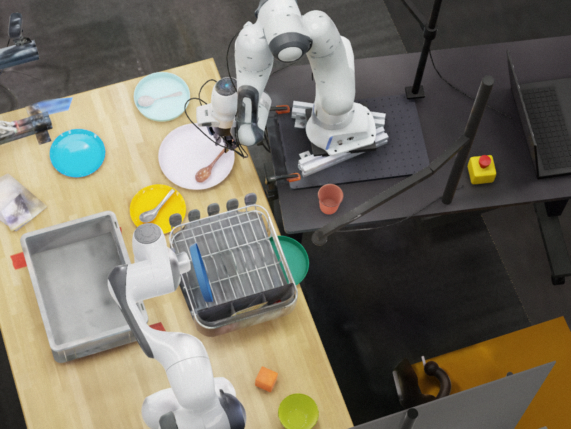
Prompt: Can you tell how far the light turquoise plate located at <164, 111> is from the camera?
Response: The image puts the light turquoise plate located at <164, 111> at a depth of 4.5 m.

Prompt: Can you tell how far the spot at pixel <38, 246> is from the camera?
Response: The image puts the spot at pixel <38, 246> at a depth of 4.2 m.

Prompt: Can you tell how far the wooden spoon located at <206, 173> is from the camera?
Response: The image puts the wooden spoon located at <206, 173> at a depth of 4.4 m.

Prompt: Can you tell how far the spot at pixel <206, 139> is from the camera?
Response: The image puts the spot at pixel <206, 139> at a depth of 4.4 m.

